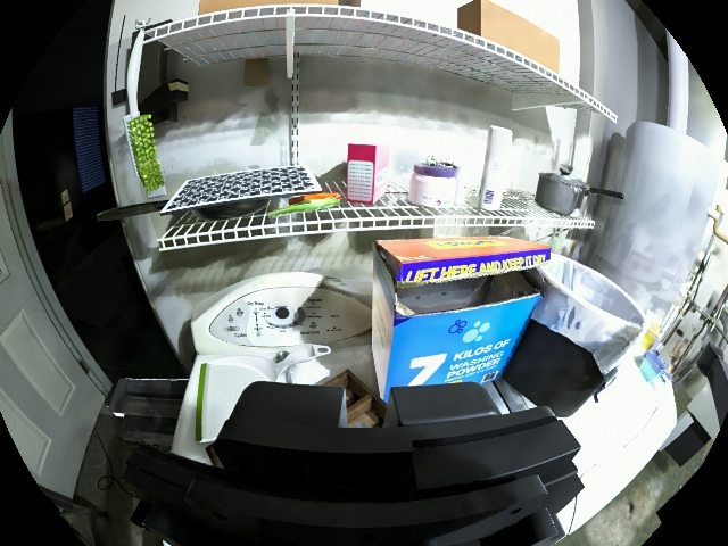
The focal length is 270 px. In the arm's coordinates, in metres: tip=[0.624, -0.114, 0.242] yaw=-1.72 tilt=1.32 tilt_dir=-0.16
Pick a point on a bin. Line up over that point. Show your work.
Bin: at (579, 360)
Where the gripper would land: (354, 506)
Error right in the picture ≈ 0.390 m
Error up in the picture ≈ 0.143 m
Picture right, in the arm's axes = (cos(yaw), sin(yaw)) = (cos(-1.72), sin(-1.72)) = (-0.149, -0.989)
Picture up, in the arm's axes = (-sin(yaw), cos(yaw)) = (0.989, -0.149)
Move = error right × picture right + error up × picture up = 0.390 × (-0.149, -0.989) + 0.143 × (0.989, -0.149) = (0.083, -0.407) m
New position = tip + move = (0.624, -0.114) + (0.083, -0.407) = (0.707, -0.521) m
Distance to move = √(0.083² + (-0.407)²) = 0.415 m
Already lined up (within 0.02 m)? 0.415 ≥ 0.02, so no
